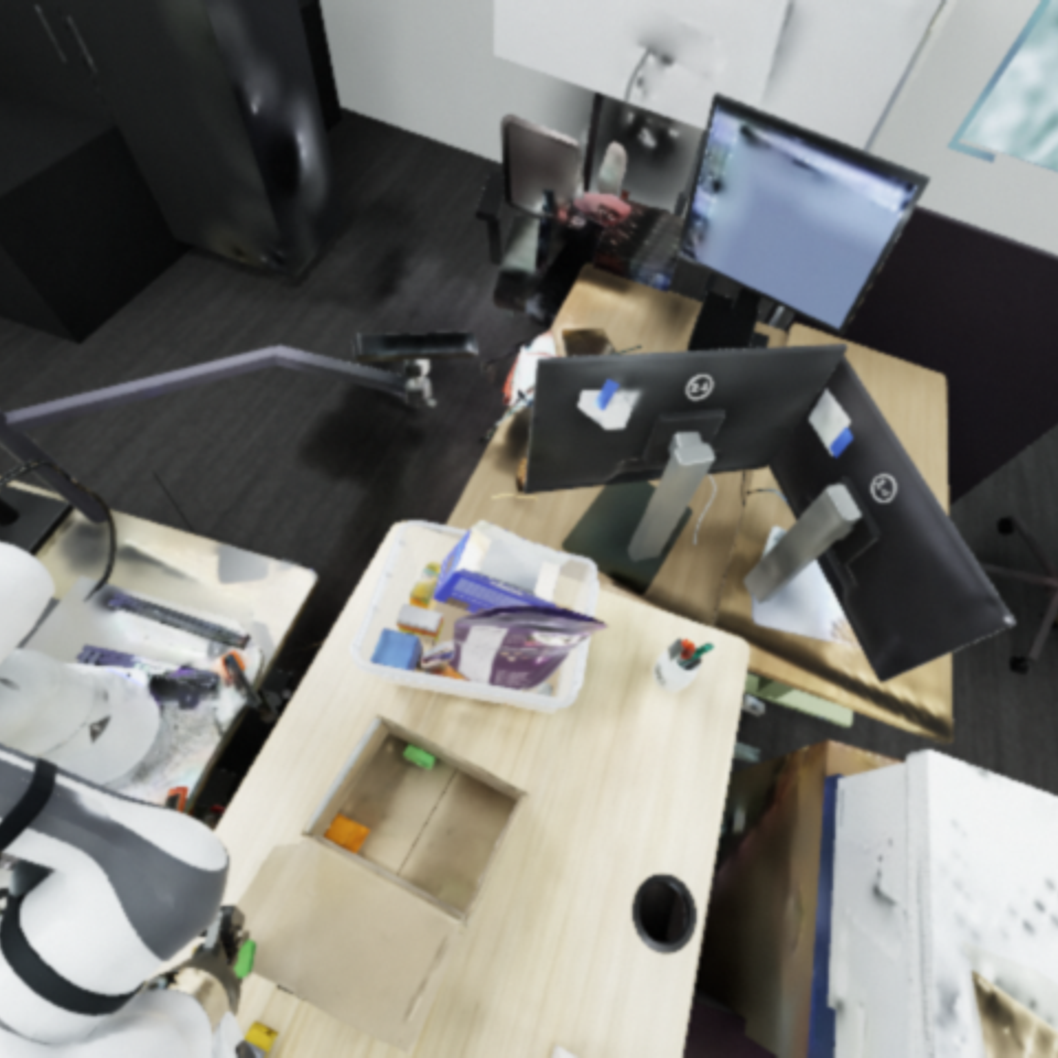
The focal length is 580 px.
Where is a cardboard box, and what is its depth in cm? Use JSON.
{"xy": [344, 962], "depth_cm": 66.4}
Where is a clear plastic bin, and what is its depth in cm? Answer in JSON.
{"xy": [411, 538], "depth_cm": 91.9}
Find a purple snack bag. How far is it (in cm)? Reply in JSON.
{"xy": [547, 631], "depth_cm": 76.0}
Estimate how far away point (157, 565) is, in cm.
100.8
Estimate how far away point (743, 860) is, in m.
1.380
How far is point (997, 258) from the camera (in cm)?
147.4
